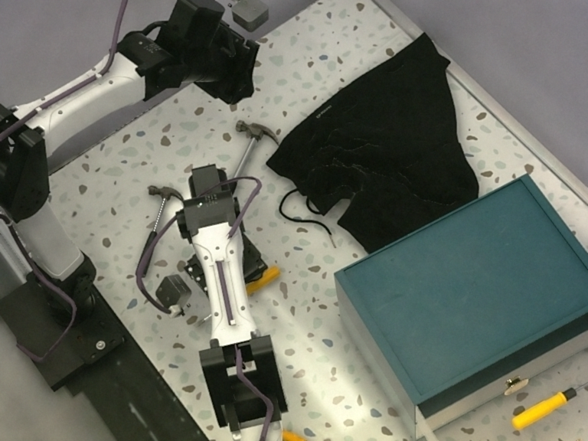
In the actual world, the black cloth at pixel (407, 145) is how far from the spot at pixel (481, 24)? Approx. 0.8 ft
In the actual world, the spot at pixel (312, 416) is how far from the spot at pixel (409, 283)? Approx. 0.9 ft
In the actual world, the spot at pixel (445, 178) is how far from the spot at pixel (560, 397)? Approx. 1.4 ft
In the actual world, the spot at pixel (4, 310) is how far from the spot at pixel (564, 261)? Approx. 2.9 ft
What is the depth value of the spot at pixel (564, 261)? Approx. 5.4 ft
